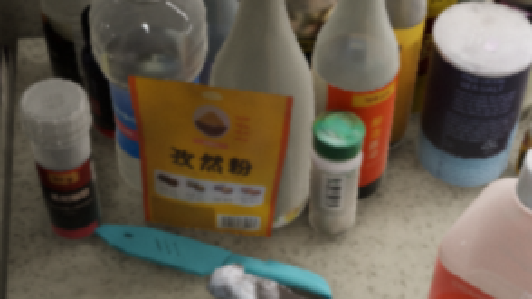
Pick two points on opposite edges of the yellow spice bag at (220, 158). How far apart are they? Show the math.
Real size ≈ 11.0 cm
Opposite edges: (139, 148), (282, 167)
Size in the image = sqrt((282 - 139)^2 + (167 - 148)^2) = 144 px
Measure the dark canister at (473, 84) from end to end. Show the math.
Real size ≈ 16.0 cm
Opposite edges: (449, 182), (494, 3)
Size in the image = sqrt((494 - 449)^2 + (182 - 3)^2) = 185 px
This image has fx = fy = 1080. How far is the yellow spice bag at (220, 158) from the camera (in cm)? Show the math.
Depth = focal length * real size / size in the image = 1080 * 11.0 / 144 = 82.5 cm
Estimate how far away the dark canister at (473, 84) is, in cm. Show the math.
Depth = focal length * real size / size in the image = 1080 * 16.0 / 185 = 93.4 cm
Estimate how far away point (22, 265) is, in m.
0.85
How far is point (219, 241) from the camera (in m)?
0.89
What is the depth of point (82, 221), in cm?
85.9
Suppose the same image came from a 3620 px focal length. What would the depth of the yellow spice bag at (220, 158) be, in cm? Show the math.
Depth = focal length * real size / size in the image = 3620 * 11.0 / 144 = 276.5 cm
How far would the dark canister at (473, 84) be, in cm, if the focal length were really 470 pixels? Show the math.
Depth = focal length * real size / size in the image = 470 * 16.0 / 185 = 40.6 cm
